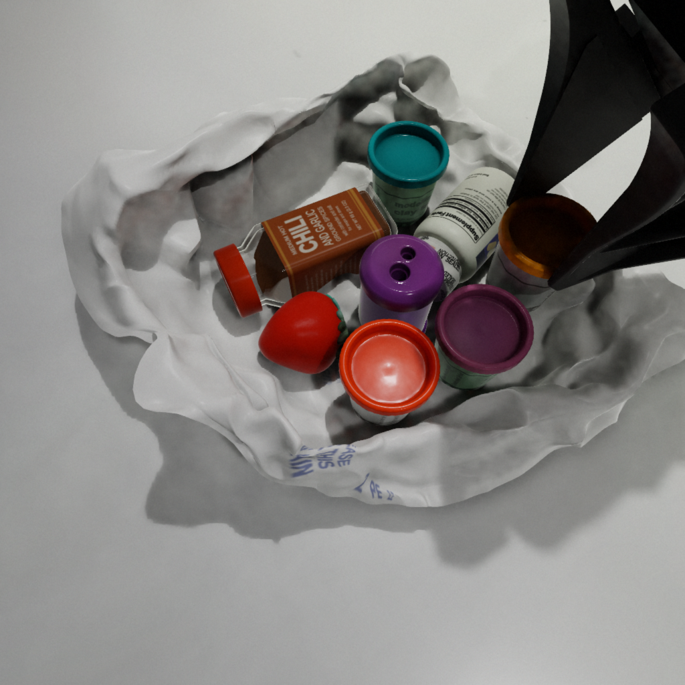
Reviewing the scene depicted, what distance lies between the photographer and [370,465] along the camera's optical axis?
0.241m

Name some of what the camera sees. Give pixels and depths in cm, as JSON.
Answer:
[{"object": "red strawberry toy", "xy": [302, 330], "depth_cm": 27.4}]

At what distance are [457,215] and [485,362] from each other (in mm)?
97

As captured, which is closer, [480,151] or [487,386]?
[487,386]

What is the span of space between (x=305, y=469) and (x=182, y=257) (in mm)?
148

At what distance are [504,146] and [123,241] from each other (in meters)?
0.255

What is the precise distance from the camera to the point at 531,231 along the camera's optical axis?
26.5 centimetres

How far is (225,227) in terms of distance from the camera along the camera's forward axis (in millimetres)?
335

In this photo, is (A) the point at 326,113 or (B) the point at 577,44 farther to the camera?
(A) the point at 326,113

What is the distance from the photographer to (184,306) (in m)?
0.305

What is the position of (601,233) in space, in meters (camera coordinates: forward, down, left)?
(0.206, -0.044, -0.105)

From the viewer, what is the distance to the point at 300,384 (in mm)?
304

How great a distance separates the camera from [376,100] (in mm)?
340

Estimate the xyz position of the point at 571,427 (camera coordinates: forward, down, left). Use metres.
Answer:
(0.260, 0.044, -0.118)

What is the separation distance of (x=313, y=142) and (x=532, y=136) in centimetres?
15.4

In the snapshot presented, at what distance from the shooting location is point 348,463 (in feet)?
0.774

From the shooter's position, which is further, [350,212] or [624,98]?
[350,212]

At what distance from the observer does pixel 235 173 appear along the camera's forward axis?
297 millimetres
